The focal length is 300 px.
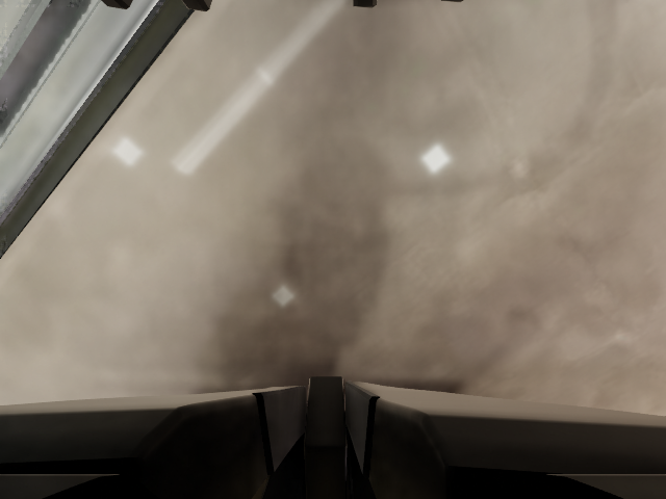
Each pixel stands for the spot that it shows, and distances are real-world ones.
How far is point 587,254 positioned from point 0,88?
0.171 metres

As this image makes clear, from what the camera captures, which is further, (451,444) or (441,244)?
(441,244)

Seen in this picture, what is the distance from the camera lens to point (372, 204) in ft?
0.275

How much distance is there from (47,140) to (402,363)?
122 millimetres

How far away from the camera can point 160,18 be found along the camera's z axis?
6.9 cm

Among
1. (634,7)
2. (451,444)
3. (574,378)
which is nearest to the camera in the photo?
(451,444)

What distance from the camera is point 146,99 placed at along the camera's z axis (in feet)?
0.243

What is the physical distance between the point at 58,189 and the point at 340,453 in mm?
99

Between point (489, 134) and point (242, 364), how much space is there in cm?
10.4

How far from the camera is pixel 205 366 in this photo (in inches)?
4.05

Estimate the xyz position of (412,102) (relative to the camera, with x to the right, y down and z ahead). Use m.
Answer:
(0.020, -0.037, 0.075)

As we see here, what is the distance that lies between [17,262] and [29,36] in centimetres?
6.2

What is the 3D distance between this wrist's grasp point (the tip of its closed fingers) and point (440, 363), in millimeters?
44

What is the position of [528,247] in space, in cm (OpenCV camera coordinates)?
(5.9, 0.0, 8.9)

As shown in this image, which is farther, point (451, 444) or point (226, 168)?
point (226, 168)

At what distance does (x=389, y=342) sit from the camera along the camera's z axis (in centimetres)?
10.0

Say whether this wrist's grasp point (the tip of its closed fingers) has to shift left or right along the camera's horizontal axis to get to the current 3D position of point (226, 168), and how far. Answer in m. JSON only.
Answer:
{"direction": "left", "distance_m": 0.027}

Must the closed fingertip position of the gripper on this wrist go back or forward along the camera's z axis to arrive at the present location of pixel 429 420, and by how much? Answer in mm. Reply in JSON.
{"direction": "back", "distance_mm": 67}

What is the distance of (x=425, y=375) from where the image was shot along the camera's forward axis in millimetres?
105

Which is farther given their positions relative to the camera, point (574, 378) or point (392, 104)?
point (574, 378)

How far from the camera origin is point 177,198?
0.271ft

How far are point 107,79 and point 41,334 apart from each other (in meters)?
0.085

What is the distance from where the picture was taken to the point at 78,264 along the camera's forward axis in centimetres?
8.9

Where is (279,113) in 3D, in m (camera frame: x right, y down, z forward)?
(-0.014, -0.035, 0.076)

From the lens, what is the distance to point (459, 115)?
0.076m

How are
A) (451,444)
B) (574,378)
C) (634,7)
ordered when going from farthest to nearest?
(574,378), (634,7), (451,444)

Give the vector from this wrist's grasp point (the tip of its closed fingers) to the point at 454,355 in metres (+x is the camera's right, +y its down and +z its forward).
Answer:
(0.044, -0.009, 0.018)
